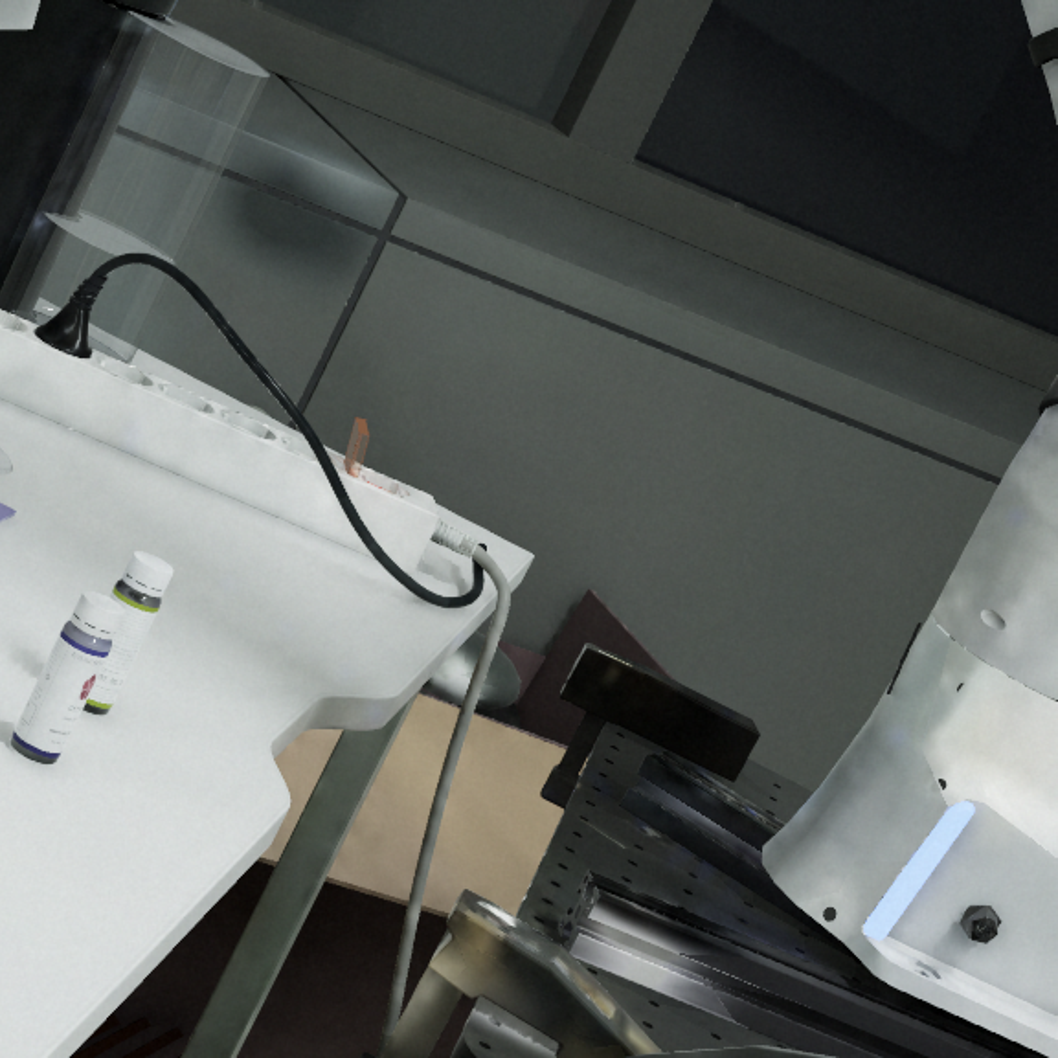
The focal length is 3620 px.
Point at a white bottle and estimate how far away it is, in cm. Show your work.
Position in the image: (54, 720)
Opposite edges: (29, 758), (88, 633)
Apparent size = √((88 - 29)² + (758 - 633)²) = 138 px
Real size ≈ 6.4 cm
Depth = focal length × real size / apparent size = 3620 × 6.4 / 138 = 167.9 cm
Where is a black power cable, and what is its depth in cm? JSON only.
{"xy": [276, 390], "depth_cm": 210.3}
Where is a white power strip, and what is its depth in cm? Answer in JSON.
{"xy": [129, 393], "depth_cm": 217.7}
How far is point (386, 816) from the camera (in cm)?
272.2
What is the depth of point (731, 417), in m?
3.423
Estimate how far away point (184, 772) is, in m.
1.690
